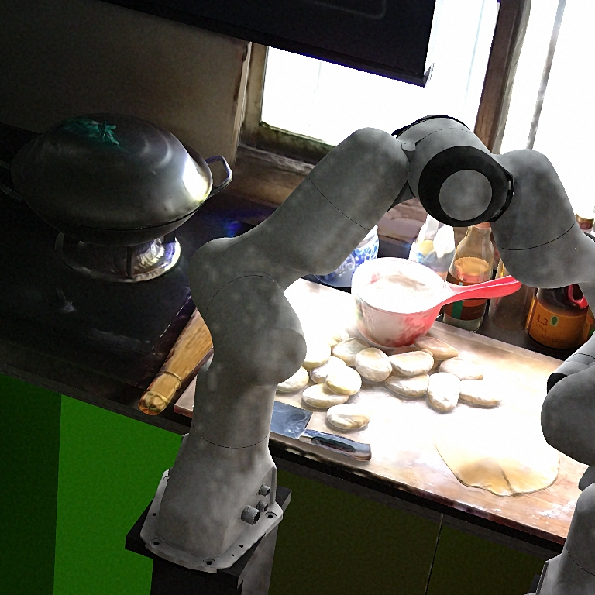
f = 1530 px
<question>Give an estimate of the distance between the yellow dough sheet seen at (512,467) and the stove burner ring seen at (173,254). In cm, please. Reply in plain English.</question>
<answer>The segment joining the yellow dough sheet seen at (512,467) and the stove burner ring seen at (173,254) has a length of 76 centimetres.</answer>
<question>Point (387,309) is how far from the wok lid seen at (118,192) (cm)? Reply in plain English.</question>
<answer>Between the wok lid seen at (118,192) and point (387,309), the distance is 50 centimetres.</answer>
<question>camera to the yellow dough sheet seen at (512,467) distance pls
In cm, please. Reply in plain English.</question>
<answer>The yellow dough sheet seen at (512,467) sits 238 centimetres from the camera.</answer>
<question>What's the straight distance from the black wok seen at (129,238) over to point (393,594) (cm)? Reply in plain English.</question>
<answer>A string stretched from the black wok seen at (129,238) to point (393,594) would measure 74 centimetres.</answer>
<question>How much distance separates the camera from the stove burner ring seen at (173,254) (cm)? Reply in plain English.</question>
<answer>The distance between the lens and the stove burner ring seen at (173,254) is 277 centimetres.</answer>
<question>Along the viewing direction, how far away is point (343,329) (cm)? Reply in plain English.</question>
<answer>The depth of point (343,329) is 264 centimetres.</answer>
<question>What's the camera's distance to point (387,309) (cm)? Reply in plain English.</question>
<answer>The distance between the lens and point (387,309) is 262 centimetres.</answer>
